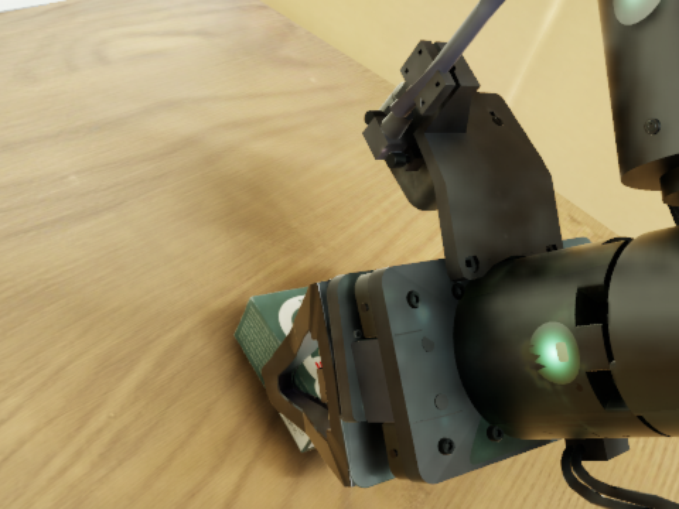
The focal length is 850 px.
Operator: In this picture, how far from the camera is the point at x=102, y=102? I need it in millimeters. Reply in plain English.
Robot: Around 455 millimeters.
Operator: Please identify which of the point at x=532, y=174 and the point at x=255, y=355 is nearest the camera. Reply in plain English.
Robot: The point at x=532, y=174, I think.
Operator: For this image, determine the depth of the point at x=355, y=505. I need it in millimeters. Reply in plain English.
Robot: I'd say 319 millimeters.
